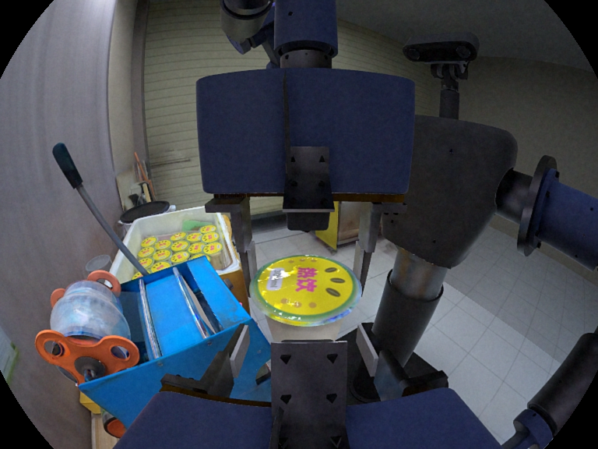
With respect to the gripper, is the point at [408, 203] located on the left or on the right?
right
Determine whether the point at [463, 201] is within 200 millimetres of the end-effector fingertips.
no
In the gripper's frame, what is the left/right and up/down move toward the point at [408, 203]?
right: 204 millimetres / up: 111 millimetres
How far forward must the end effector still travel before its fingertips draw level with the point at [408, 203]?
237 millimetres
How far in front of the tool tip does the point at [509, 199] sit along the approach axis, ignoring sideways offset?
100 millimetres
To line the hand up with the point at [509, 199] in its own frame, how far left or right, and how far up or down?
right: 343 millimetres / up: 123 millimetres
